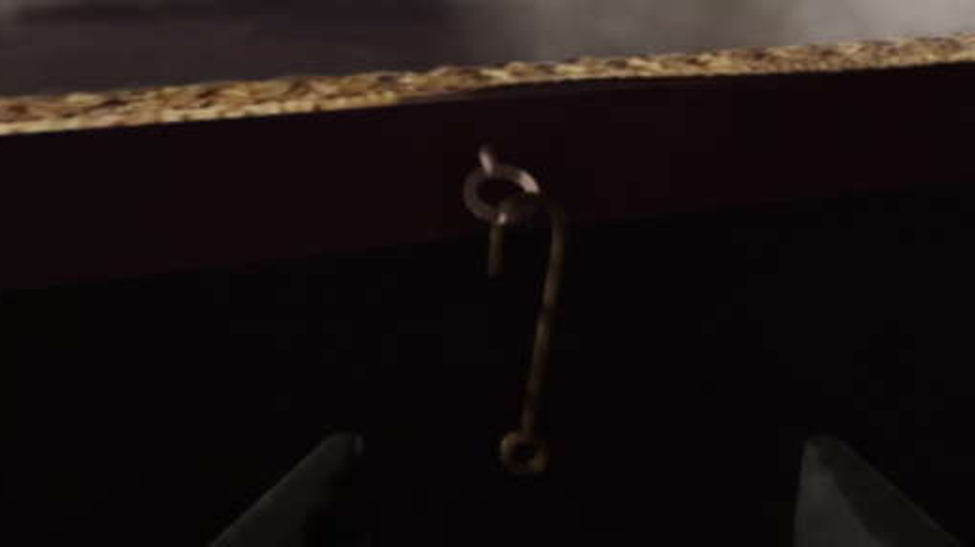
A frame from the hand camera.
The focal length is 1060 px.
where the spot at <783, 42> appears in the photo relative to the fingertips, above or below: Above.
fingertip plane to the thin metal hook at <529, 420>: 5.7 centimeters.
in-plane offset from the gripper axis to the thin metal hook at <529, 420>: Left by 0.8 centimeters, then down by 4.1 centimeters.
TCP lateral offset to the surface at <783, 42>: Right by 4.5 centimeters.
